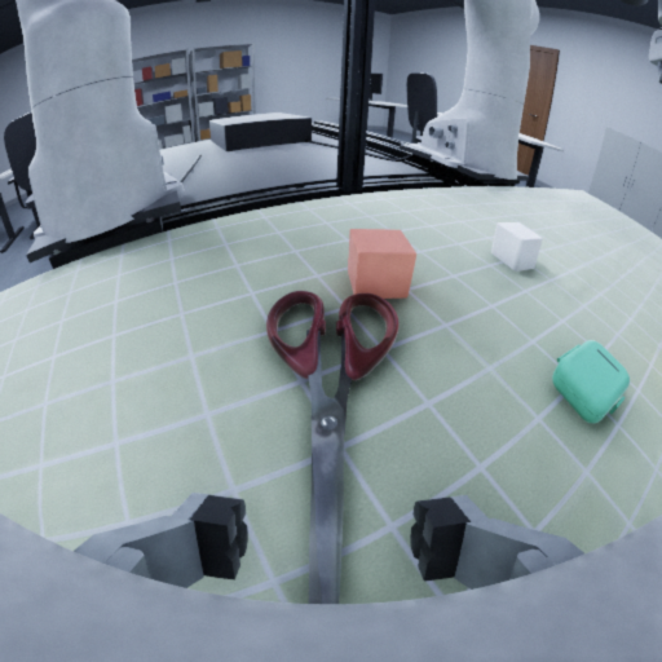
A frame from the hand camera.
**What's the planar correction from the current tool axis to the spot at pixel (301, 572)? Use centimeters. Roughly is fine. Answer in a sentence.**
The planar move that aligns the end effector with the spot at pixel (301, 572) is 1 cm left and 3 cm down.

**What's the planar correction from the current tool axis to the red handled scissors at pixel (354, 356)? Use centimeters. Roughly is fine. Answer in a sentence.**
The planar move that aligns the end effector with the red handled scissors is 1 cm right and 4 cm up.

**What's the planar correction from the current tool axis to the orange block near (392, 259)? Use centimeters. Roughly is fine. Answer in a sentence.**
The planar move that aligns the end effector with the orange block near (392, 259) is 4 cm right and 10 cm up.

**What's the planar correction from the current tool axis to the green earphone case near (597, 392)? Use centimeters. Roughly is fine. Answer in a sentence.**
The planar move that aligns the end effector with the green earphone case near (597, 392) is 14 cm right and 2 cm up.

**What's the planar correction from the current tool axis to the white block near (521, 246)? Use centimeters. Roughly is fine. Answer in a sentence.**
The planar move that aligns the end effector with the white block near (521, 246) is 16 cm right and 13 cm up.

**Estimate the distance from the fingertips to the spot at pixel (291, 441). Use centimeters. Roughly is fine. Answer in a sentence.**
The Euclidean distance from the gripper fingertips to the spot at pixel (291, 441) is 5 cm.

